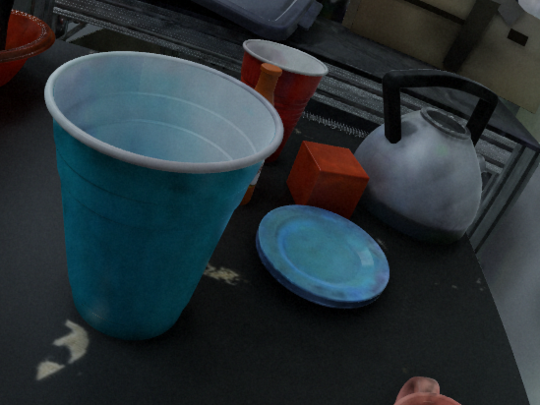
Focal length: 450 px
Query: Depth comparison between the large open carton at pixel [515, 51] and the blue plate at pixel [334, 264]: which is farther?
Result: the large open carton
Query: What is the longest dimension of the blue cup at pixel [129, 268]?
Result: 4.7 inches
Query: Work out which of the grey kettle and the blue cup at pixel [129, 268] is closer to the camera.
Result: the blue cup
